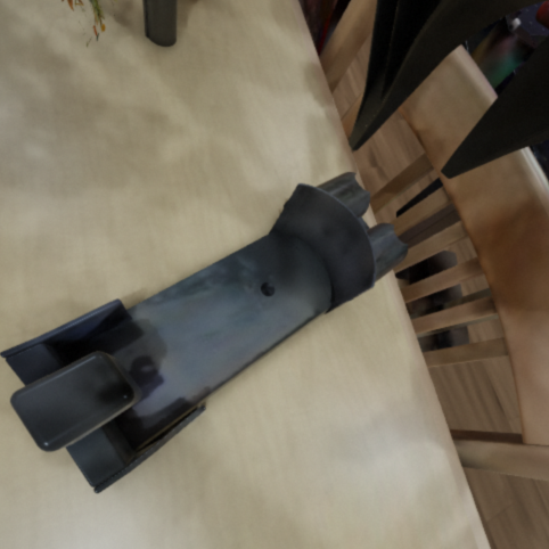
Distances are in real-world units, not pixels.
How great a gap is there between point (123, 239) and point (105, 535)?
233 mm

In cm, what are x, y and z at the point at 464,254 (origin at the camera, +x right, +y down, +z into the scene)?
(97.3, -3.0, 166.0)

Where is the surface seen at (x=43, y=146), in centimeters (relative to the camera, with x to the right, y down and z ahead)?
(-21.2, -10.4, 25.3)

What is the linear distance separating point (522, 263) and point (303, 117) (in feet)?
0.94

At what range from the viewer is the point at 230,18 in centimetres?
42.4

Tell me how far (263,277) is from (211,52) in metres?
0.29

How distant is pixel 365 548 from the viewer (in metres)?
0.20

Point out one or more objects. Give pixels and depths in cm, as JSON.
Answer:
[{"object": "crevice nozzle", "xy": [157, 9], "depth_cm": 33.3}]

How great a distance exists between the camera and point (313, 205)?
10.41 inches

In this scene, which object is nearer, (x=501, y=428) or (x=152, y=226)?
(x=152, y=226)

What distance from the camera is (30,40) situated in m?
0.30

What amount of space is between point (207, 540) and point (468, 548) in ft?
0.85

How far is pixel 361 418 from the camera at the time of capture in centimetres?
24.9

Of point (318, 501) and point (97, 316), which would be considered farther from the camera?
point (318, 501)

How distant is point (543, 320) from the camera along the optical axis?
0.28 m

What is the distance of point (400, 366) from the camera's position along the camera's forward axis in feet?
0.96

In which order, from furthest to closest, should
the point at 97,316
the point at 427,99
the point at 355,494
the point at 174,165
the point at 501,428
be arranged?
the point at 501,428, the point at 427,99, the point at 174,165, the point at 355,494, the point at 97,316

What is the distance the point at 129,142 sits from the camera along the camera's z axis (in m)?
0.29
